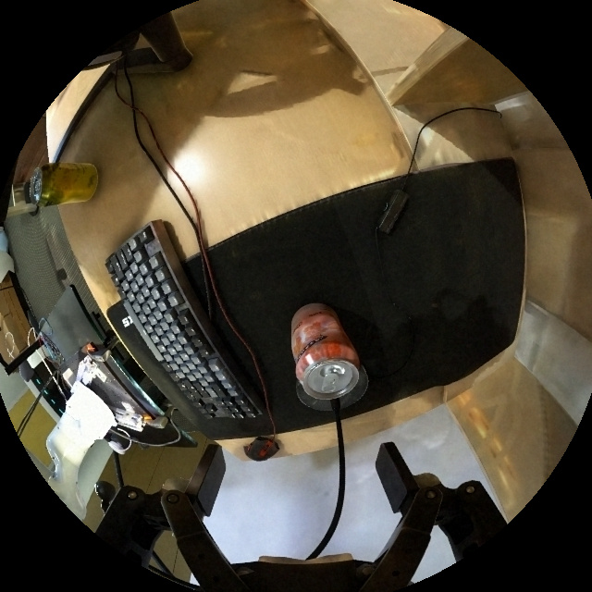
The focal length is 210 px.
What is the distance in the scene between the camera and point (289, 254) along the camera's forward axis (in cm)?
26.4

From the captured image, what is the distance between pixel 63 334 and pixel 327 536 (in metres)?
0.794

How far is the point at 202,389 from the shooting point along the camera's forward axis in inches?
12.61

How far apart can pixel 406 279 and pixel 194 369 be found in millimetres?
351

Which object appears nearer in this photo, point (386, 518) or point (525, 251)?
point (525, 251)

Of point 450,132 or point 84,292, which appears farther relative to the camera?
point 84,292

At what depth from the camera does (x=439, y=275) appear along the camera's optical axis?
259 millimetres

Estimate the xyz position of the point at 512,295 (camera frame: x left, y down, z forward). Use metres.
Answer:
(-0.427, -0.001, 0.267)

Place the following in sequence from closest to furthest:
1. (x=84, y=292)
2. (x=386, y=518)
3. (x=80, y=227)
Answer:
(x=80, y=227)
(x=386, y=518)
(x=84, y=292)

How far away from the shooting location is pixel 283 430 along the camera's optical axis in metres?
0.406

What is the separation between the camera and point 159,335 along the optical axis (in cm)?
27.9

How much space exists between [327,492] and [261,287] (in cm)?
80.0

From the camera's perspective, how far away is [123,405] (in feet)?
1.428

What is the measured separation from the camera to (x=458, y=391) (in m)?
0.364

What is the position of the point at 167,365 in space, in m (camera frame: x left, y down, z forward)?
(0.217, 0.118, 0.306)

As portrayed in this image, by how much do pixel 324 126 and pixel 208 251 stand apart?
0.219m

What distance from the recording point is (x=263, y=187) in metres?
0.235

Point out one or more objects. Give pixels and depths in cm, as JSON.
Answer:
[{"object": "yellow can", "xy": [77, 191], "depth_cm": 17.2}, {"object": "black gooseneck stand", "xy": [353, 393], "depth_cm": 32.9}, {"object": "small black box", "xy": [390, 217], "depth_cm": 22.5}]
